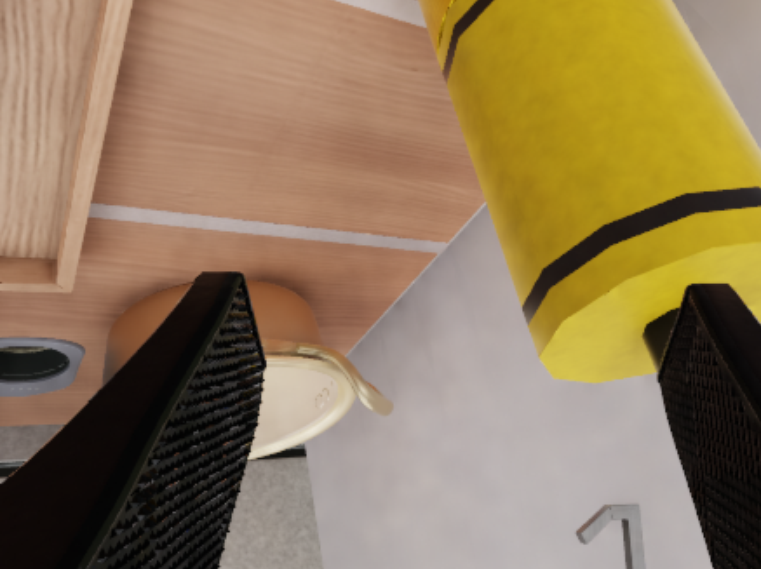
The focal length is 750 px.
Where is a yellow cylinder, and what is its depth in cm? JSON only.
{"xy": [580, 32], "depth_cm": 21.2}
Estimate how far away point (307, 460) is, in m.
0.639
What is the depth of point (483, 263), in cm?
45.5
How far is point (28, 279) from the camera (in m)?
0.371
